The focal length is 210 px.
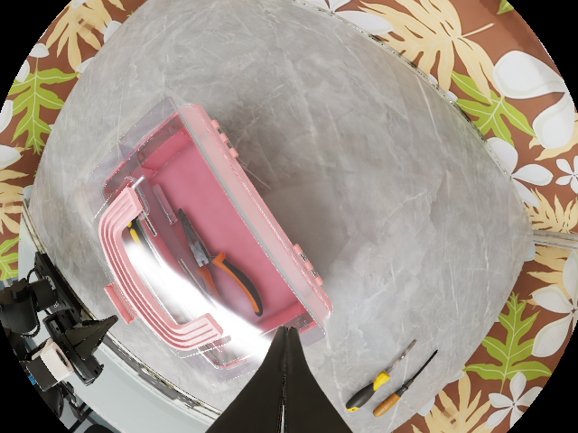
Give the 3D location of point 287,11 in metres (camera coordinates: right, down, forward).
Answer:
(-0.002, -0.349, 0.239)

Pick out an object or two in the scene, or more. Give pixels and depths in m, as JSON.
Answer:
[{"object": "pink tool box", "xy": [188, 225], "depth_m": 0.127}]

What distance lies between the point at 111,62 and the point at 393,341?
0.732 metres

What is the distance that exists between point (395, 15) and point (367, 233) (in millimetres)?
349

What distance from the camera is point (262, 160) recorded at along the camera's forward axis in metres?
0.252

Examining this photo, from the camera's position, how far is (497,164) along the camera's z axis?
258 mm

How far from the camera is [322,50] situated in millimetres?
245

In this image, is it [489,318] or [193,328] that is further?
[489,318]

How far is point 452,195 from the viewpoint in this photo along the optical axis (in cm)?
25.9

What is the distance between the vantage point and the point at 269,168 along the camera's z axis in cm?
25.3

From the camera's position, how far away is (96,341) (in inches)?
5.74

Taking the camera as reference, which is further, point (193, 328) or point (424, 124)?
point (424, 124)

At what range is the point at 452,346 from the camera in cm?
27.4

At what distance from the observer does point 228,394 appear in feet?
0.884

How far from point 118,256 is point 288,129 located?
0.756ft

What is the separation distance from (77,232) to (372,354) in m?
0.560

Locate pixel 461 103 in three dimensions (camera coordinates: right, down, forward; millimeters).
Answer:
(317, -209, 258)
